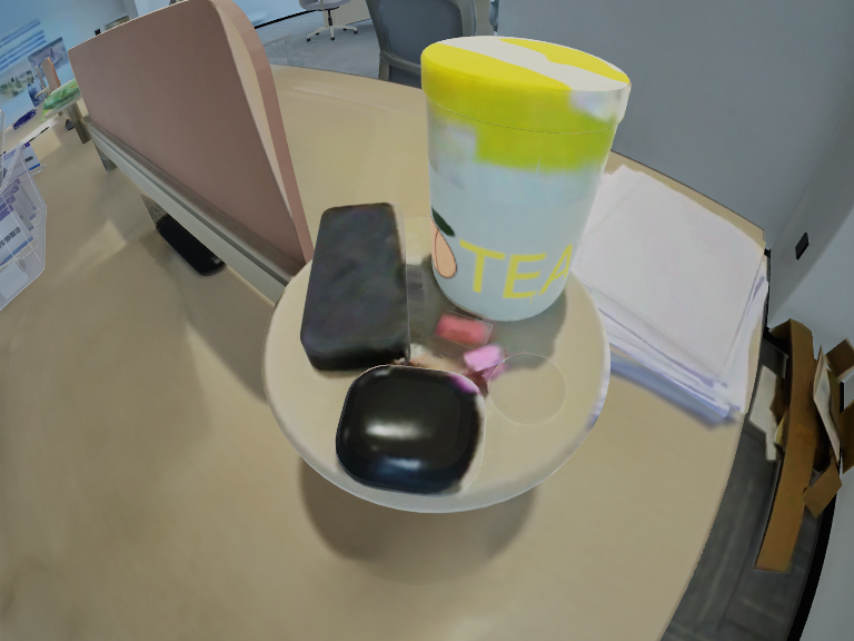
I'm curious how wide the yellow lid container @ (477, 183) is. 7.0 centimeters
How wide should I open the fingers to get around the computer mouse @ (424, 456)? 5.7 centimeters
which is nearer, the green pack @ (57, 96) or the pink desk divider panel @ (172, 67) the pink desk divider panel
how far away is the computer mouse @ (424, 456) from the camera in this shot 14.0 centimeters
